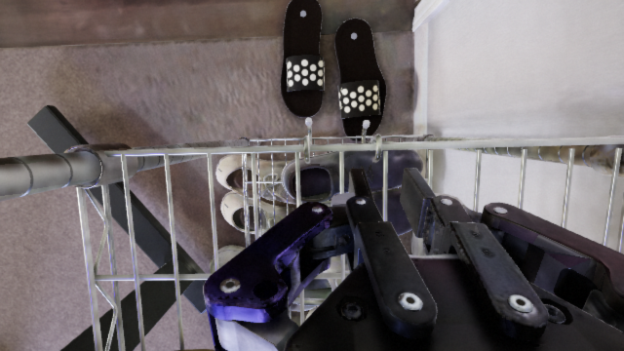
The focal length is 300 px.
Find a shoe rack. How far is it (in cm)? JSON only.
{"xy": [57, 172], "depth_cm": 16.9}
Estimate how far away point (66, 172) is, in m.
0.176
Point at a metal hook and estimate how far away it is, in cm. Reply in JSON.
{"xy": [306, 139], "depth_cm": 19.8}
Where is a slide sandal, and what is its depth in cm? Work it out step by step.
Location: (359, 66)
Opposite edges: (340, 79), (383, 75)
Size in pixels = √((383 − 340)² + (79 − 75)²) = 43 px
True size ≈ 10.5 cm
Depth = focal length × true size ÷ size in pixels = 300 × 10.5 ÷ 43 = 73.3 cm
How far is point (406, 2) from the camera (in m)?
0.734
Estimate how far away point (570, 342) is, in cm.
6.7
